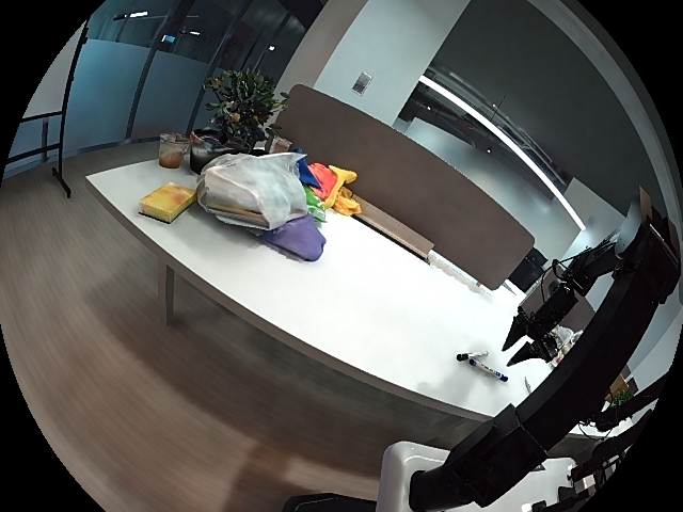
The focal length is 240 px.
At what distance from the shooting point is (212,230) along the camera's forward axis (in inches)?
15.03

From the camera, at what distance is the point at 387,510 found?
0.505 ft

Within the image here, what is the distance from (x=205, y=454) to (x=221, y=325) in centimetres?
61.6

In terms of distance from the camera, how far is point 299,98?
0.764 meters

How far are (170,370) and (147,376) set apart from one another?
10.3cm

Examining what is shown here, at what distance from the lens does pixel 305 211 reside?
452mm

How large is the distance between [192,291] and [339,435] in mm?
1005

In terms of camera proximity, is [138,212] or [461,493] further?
[138,212]

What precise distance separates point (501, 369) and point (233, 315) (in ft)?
3.795

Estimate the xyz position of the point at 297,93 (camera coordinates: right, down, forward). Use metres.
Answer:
(-0.168, -0.618, 0.756)

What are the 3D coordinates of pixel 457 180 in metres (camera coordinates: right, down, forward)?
(0.430, -0.279, 0.790)

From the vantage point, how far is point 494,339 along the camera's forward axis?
601mm

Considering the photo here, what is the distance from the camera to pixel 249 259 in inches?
14.78

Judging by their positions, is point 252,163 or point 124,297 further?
point 124,297

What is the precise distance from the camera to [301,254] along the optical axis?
436 mm

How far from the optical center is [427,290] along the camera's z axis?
24.82 inches
